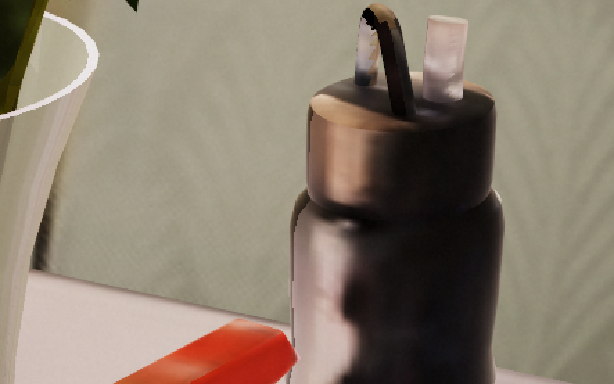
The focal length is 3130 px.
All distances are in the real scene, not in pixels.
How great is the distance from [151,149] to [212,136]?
0.038 meters

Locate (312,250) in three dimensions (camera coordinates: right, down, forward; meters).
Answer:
(0.002, 0.019, 1.041)

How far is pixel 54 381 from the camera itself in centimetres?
139.3

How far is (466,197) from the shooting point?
1.037 meters

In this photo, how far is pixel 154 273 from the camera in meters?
1.687

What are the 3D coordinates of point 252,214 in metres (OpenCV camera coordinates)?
(-0.029, 0.012, 1.654)

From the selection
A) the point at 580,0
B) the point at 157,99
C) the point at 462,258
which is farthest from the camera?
the point at 157,99

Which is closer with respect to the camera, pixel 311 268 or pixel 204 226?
pixel 311 268

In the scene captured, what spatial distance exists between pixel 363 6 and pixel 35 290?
9.82 inches

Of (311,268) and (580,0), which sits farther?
(580,0)

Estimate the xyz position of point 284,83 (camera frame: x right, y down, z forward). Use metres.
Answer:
(-0.012, -0.057, 1.640)

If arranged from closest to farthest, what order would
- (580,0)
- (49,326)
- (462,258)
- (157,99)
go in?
(462,258) < (49,326) < (580,0) < (157,99)

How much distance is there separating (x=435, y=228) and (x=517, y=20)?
1.848 feet

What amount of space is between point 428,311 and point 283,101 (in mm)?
613

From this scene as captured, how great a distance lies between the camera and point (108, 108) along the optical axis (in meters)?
1.691

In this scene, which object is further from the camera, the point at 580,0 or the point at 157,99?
the point at 157,99

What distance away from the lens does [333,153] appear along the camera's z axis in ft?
3.382

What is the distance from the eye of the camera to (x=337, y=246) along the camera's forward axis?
3.391 ft

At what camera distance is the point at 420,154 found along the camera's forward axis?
102.3 centimetres

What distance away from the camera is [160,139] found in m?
1.677

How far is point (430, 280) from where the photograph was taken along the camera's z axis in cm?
103.3

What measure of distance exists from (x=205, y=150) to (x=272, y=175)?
42mm

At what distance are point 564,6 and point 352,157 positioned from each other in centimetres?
56.4
